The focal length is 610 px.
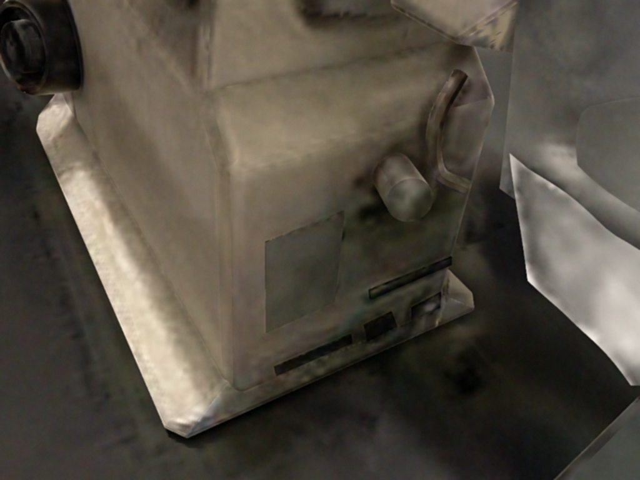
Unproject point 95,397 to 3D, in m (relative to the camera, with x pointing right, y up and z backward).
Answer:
(-0.083, -0.059, -0.226)

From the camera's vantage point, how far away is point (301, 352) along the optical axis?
22.4 centimetres

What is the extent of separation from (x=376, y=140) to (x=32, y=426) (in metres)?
0.156

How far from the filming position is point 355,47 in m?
0.176

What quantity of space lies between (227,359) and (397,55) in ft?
0.375

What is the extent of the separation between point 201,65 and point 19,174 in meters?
0.198

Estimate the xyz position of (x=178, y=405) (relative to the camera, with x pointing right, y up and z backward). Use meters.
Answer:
(-0.050, -0.059, -0.216)

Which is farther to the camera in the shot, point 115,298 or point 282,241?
point 115,298

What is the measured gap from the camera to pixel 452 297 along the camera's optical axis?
0.864ft

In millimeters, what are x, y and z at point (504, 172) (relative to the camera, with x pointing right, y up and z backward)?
(28, 10, -93)

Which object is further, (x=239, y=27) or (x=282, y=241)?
(x=282, y=241)

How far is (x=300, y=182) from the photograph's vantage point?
0.565 ft

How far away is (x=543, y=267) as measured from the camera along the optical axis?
7.8 cm

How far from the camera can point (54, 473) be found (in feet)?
0.670

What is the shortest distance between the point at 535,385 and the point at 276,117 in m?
0.166

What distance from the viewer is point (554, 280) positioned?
76mm

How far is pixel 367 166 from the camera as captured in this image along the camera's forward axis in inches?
7.20

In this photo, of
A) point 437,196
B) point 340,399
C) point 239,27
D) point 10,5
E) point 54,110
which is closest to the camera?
point 239,27

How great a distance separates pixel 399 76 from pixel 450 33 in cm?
6.9

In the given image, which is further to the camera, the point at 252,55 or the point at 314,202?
the point at 314,202

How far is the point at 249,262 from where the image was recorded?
0.593ft

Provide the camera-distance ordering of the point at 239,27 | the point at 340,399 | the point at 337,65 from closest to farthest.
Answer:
1. the point at 239,27
2. the point at 337,65
3. the point at 340,399
